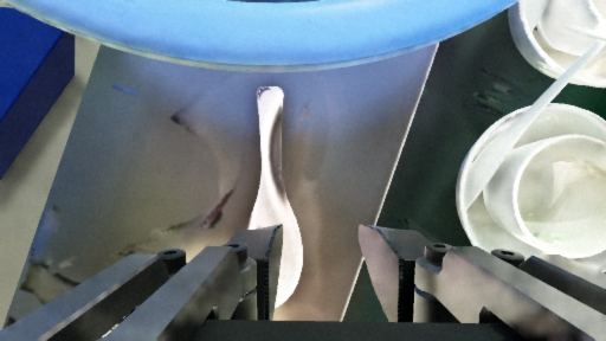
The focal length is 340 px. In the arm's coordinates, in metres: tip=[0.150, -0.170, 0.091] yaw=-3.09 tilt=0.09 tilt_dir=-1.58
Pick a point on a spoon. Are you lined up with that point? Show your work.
Spoon: at (504, 143)
Where the gripper would land: (314, 210)
Offset right in the picture ≈ 0.115 m
Offset up in the picture ≈ 0.041 m
Picture right, in the arm's axes = (cos(yaw), sin(yaw)) = (cos(-3.09), sin(-3.09)) = (-0.999, -0.052)
Picture up, in the arm's axes = (-sin(yaw), cos(yaw)) = (0.052, -0.999)
Move = offset right × picture right + offset up × picture up = 0.115 × (-0.999, -0.052) + 0.041 × (0.052, -0.999) = (-0.113, -0.047) m
Target = tip + move = (0.150, -0.170) + (-0.113, -0.047) = (0.037, -0.217) m
Length of the move = √((-0.113)² + (-0.047)²) = 0.122 m
Lined up (within 0.02 m)? 0.122 ≥ 0.02, so no
